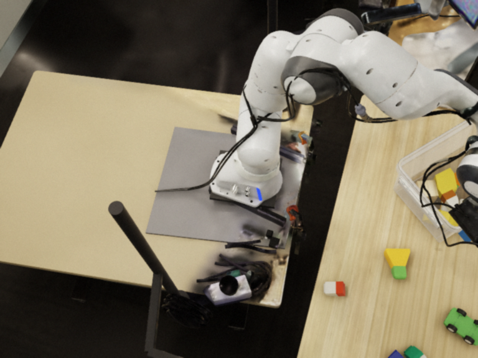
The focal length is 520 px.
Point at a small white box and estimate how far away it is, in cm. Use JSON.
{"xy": [225, 294], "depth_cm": 141.4}
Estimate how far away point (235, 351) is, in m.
2.222
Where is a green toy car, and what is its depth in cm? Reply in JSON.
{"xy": [456, 324], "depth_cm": 134.4}
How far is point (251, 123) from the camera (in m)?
1.265
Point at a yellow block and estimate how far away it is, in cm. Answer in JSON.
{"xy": [448, 190], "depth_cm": 145.7}
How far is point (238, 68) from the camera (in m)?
2.881
